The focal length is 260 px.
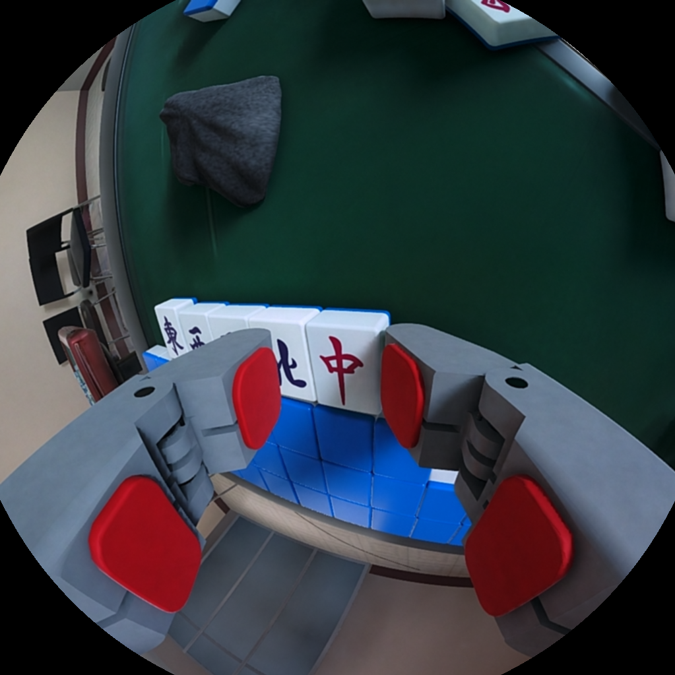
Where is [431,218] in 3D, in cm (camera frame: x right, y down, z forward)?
(3.8, -4.8, 9.2)

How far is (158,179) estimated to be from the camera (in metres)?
0.138

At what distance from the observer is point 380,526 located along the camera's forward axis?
172 millimetres

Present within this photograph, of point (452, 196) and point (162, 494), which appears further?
point (452, 196)

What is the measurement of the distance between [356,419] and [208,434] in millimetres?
77

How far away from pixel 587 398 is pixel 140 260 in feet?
1.151

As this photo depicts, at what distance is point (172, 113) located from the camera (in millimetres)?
71

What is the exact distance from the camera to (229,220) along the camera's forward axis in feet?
0.427

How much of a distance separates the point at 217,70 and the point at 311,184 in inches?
4.56

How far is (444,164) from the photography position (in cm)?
8.0

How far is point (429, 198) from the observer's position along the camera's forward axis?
3.50 inches

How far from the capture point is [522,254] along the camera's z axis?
0.082m

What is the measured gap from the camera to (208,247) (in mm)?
145

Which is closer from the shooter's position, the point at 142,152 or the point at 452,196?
the point at 452,196

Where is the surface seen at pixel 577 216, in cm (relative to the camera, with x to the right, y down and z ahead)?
(9.7, -4.9, 6.4)

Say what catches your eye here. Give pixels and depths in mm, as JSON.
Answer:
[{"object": "tile", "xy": [380, 518], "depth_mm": 165}, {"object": "grey cloth", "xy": [234, 163], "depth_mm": 97}]

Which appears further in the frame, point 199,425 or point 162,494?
point 199,425

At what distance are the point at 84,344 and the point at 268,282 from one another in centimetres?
156.8
